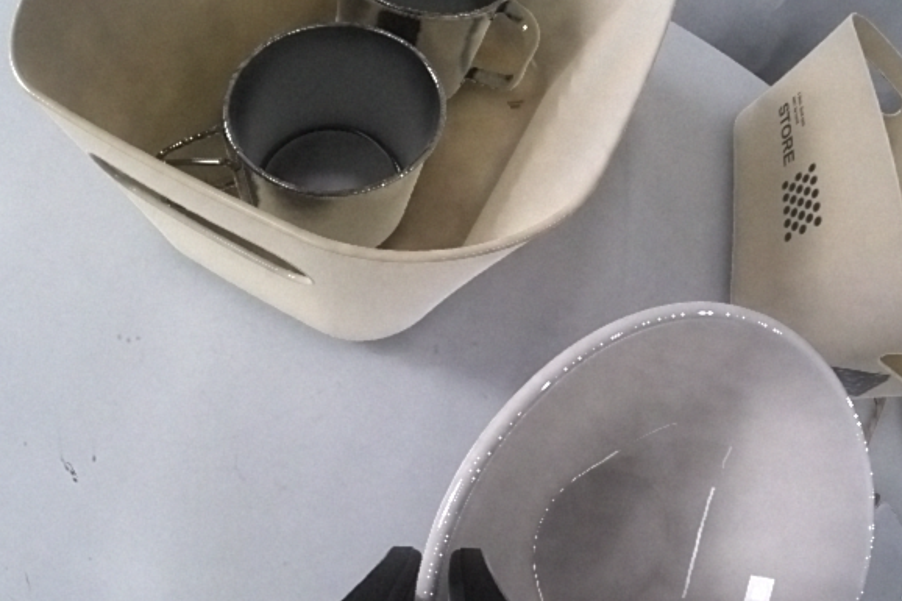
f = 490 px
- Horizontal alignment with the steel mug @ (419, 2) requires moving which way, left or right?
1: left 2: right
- 1
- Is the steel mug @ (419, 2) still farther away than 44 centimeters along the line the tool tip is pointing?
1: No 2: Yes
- 1
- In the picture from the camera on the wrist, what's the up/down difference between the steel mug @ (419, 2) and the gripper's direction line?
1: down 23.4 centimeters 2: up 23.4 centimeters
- 2
